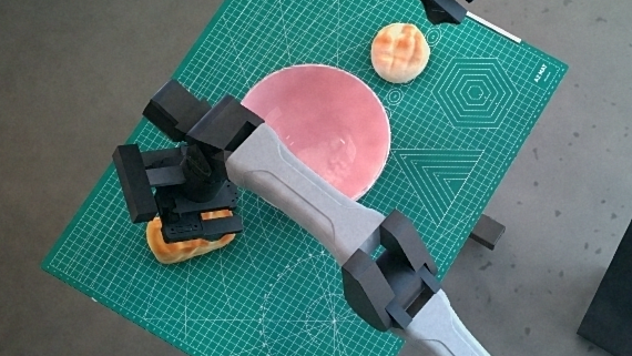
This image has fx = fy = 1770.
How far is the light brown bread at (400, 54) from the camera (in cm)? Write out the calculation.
Real size ~ 7.9 cm
Opposite edges: (400, 23), (400, 82)
Size in pixels = 82 - 23 = 59 px
Distance = focal length * real size / size in pixels = 1770 * 7.9 / 59 = 237.0 cm
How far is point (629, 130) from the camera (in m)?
3.146
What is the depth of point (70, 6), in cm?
319.7
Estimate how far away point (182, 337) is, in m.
2.217
